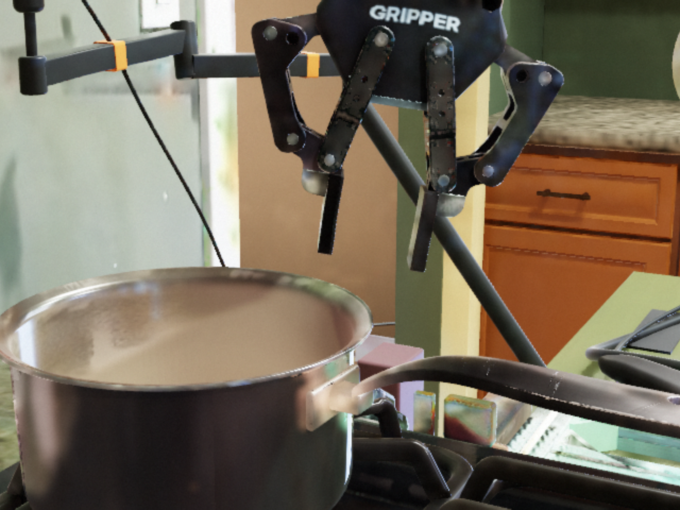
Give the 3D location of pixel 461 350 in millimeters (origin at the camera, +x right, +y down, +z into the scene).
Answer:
(264, 206, 2342)

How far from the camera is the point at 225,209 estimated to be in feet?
4.757

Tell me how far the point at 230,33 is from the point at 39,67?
593 millimetres

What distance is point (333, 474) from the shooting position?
0.495 meters

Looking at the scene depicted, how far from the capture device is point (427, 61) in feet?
1.529

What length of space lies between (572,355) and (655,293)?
11.64 inches

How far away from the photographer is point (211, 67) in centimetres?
100.9

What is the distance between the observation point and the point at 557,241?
2.286m

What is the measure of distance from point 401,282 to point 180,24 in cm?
142.8

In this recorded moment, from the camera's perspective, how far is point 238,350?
605 mm

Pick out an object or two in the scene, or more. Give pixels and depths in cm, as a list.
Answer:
- saucepan (149, 413): 44.1 cm

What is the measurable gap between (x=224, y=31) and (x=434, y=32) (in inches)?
38.03

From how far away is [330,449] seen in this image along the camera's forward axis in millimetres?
490

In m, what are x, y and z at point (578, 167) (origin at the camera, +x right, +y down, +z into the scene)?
(0.491, -0.181, 2.230)

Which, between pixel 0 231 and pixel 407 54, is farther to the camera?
pixel 0 231

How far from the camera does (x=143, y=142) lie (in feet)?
4.245

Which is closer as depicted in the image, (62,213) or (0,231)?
(0,231)

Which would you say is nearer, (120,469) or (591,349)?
(120,469)
